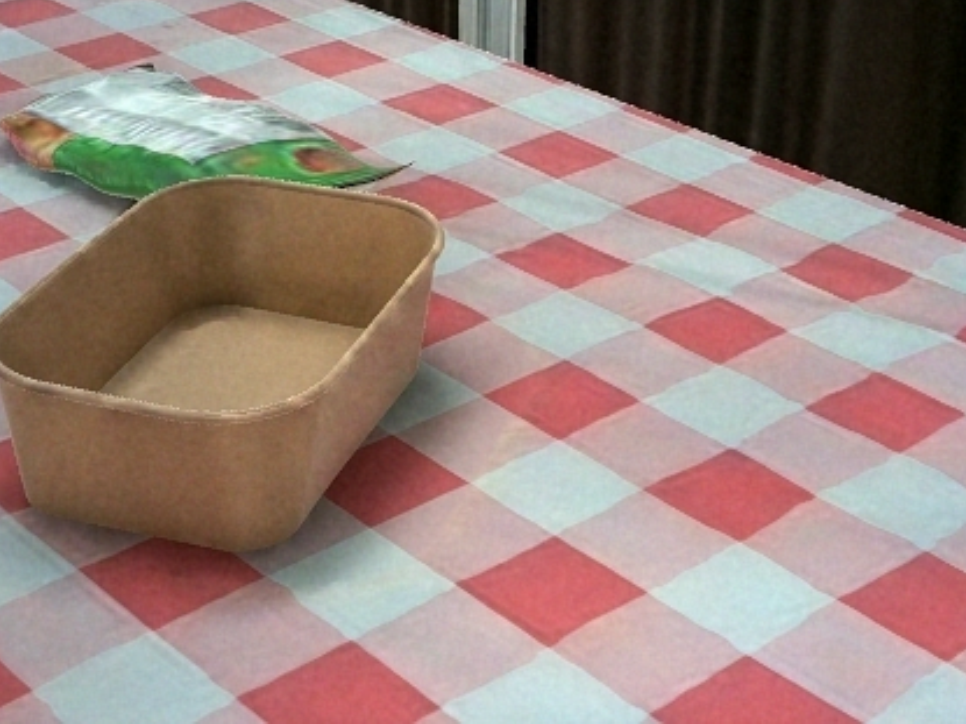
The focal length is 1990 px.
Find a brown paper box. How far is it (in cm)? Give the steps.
Position in the image: (187, 336)
Opposite edges: (2, 311), (402, 393)
Span in pixels = sqrt((402 - 2)^2 + (393 - 311)^2) = 408 px
Physical span: about 13.7 cm
Distance from the camera = focal length * physical span / span in pixels = 1990 * 13.7 / 408 = 66.8 cm
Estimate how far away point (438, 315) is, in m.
0.758
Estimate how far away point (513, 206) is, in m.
0.850
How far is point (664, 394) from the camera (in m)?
0.708
